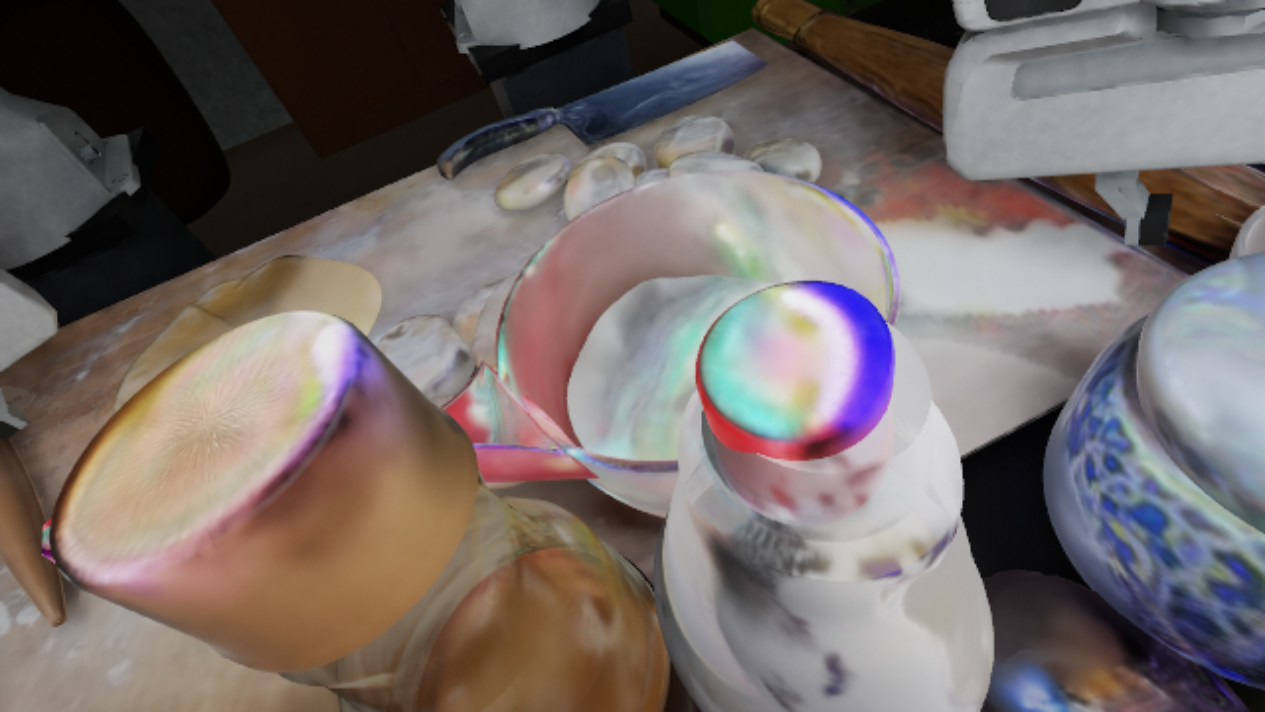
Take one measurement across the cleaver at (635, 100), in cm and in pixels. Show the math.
Physical span ≈ 29.3 cm
Opposite edges: (438, 169), (760, 58)
Span in the image = √((760 − 438)² + (169 − 58)²) = 341 px
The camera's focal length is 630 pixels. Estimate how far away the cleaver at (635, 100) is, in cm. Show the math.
Distance from the camera = focal length × physical span / span in the image = 630 × 29.3 / 341 = 54.1 cm
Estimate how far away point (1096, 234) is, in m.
0.347
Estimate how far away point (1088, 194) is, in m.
0.354
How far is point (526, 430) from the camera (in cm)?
22.4
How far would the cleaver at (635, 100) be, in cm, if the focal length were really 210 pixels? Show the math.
Distance from the camera = focal length × physical span / span in the image = 210 × 29.3 / 341 = 18.0 cm
